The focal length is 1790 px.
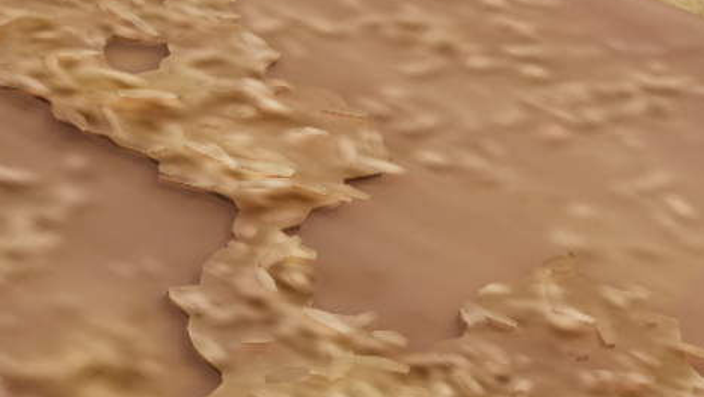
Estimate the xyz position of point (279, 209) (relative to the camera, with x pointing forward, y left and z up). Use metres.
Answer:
(0.249, 0.010, -0.001)

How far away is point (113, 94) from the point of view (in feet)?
0.87

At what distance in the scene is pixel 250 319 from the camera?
0.23 metres

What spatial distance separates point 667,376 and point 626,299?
0.049ft

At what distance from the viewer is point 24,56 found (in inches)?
10.76

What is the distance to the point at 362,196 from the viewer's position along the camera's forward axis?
25.0cm

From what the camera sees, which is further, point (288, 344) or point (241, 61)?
point (241, 61)

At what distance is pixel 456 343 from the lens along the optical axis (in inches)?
9.08

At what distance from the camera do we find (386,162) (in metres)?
0.26

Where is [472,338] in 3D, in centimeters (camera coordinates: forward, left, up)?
(23.1, -1.6, -1.8)

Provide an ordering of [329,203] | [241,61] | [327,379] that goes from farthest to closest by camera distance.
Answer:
[241,61] → [329,203] → [327,379]

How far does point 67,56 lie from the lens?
0.900 feet

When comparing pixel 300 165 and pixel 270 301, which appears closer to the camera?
pixel 270 301

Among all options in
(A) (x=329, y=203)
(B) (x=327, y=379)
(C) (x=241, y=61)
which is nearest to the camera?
(B) (x=327, y=379)

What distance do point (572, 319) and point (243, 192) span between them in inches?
1.96

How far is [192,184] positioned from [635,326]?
0.07m

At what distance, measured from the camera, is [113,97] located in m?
0.27

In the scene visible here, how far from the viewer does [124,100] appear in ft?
0.87

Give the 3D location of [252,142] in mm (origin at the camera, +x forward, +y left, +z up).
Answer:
(261, 14, 8)

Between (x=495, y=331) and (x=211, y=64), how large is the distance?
7.0cm

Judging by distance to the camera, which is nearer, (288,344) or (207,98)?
(288,344)
